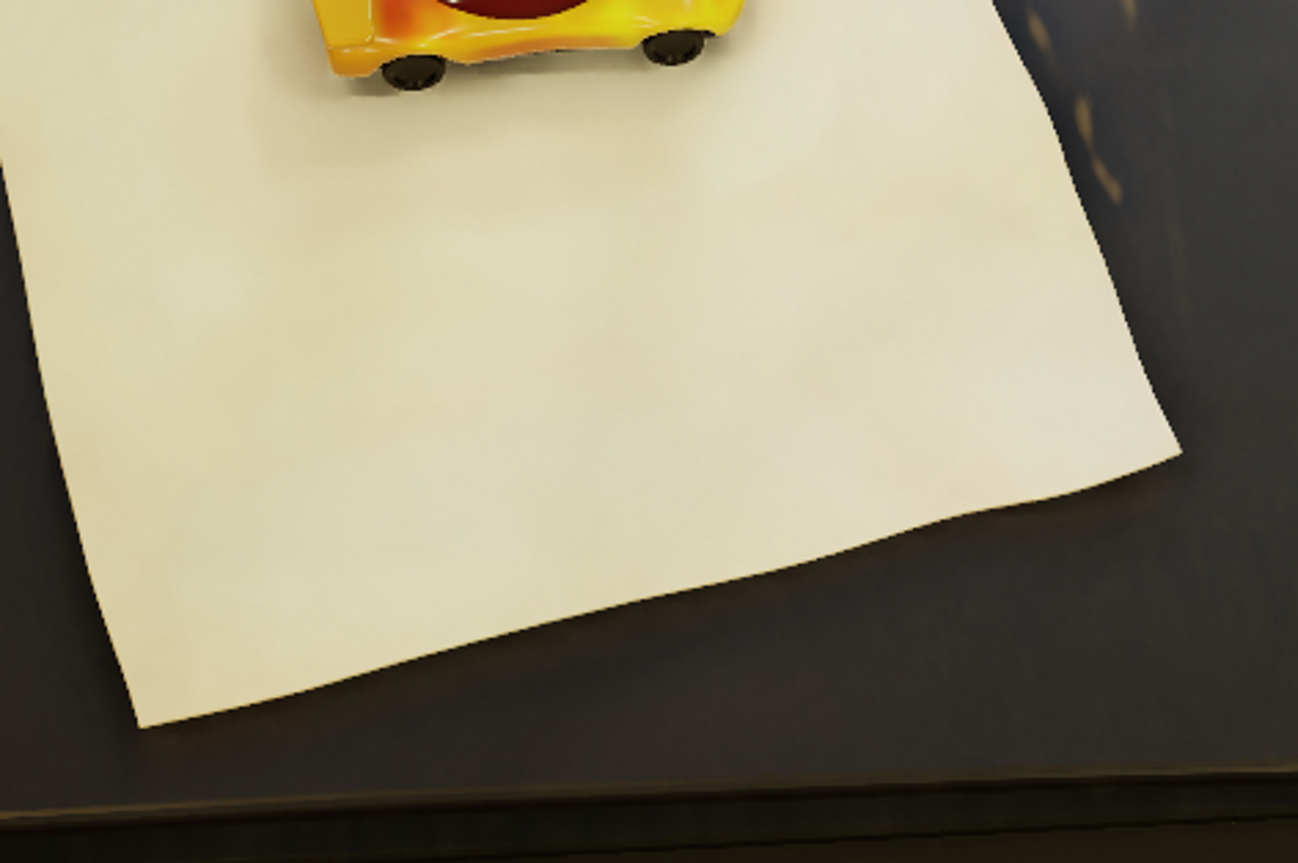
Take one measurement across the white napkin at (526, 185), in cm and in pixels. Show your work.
True size ≈ 16.6 cm
Edge pixels: (30, 313), (1020, 59)
Apparent size = √((1020 − 30)² + (313 − 59)²) = 1022 px
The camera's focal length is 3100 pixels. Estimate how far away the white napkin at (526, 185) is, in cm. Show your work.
Distance from the camera = focal length × true size / apparent size = 3100 × 16.6 / 1022 = 50.4 cm
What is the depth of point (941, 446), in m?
0.48
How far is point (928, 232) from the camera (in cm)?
50.5
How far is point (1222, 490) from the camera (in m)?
0.49
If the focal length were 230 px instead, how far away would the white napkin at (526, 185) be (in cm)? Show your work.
Distance from the camera = focal length × true size / apparent size = 230 × 16.6 / 1022 = 3.7 cm
